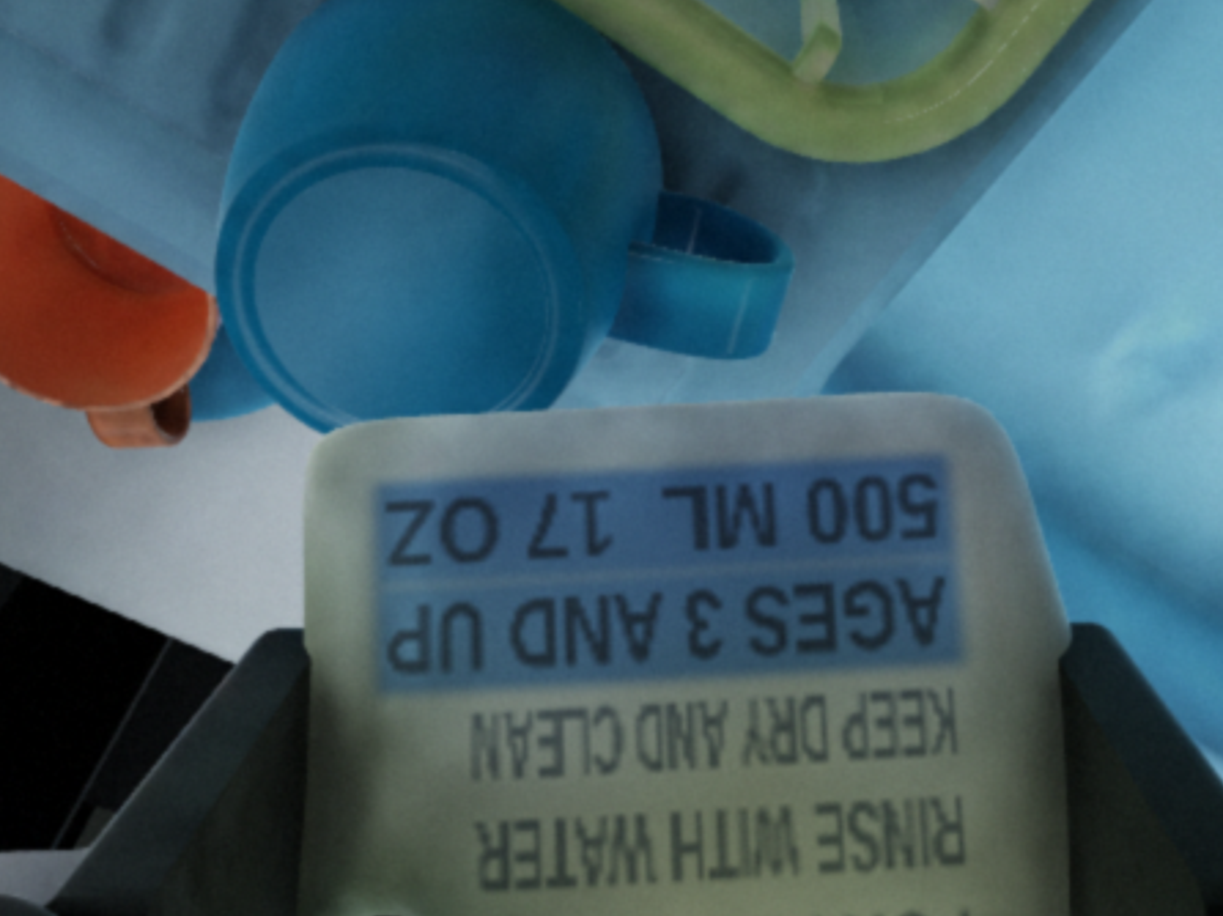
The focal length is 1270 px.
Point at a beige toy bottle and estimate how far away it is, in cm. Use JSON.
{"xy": [807, 695], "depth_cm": 9.0}
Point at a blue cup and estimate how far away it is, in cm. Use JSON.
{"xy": [423, 267], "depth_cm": 14.4}
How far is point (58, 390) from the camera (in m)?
0.271
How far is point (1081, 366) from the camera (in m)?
0.271
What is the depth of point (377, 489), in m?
0.093
